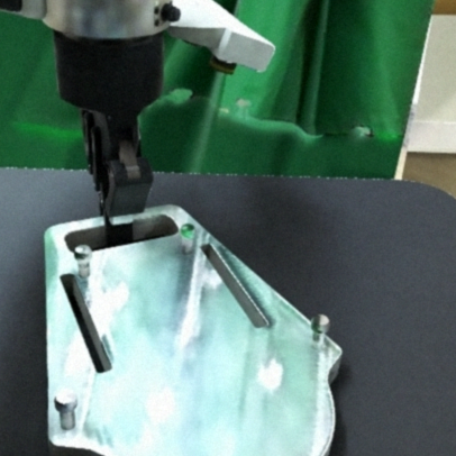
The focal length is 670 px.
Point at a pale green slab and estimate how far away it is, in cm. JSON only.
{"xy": [257, 374], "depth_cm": 41.5}
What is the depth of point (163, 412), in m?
0.383
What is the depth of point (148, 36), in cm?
45.5
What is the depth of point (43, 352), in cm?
44.6
